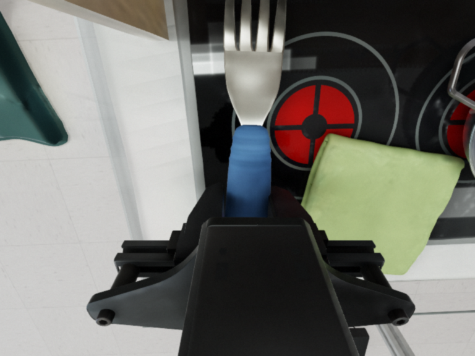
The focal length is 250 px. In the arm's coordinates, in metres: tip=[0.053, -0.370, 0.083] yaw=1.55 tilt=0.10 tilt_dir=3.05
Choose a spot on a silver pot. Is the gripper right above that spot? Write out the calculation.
Silver pot: at (467, 141)
Where the gripper would land: (243, 168)
Error right in the image ≈ 0.128 m
Error up in the image ≈ 0.027 m
Image right, in the arm's axes = (cos(yaw), sin(yaw)) = (cos(1.55), sin(1.55)) = (0.021, 1.000)
Image up, in the arm's axes = (-sin(yaw), cos(yaw)) = (-1.000, 0.021)
Move = error right × image right + error up × image up = 0.128 × (0.021, 1.000) + 0.027 × (-1.000, 0.021) = (-0.024, 0.129) m
New position = tip + move = (0.053, -0.370) + (-0.024, 0.129) = (0.029, -0.241) m
Distance to move = √((-0.024)² + 0.129²) = 0.131 m
Lined up (within 0.02 m)? 0.131 ≥ 0.02, so no
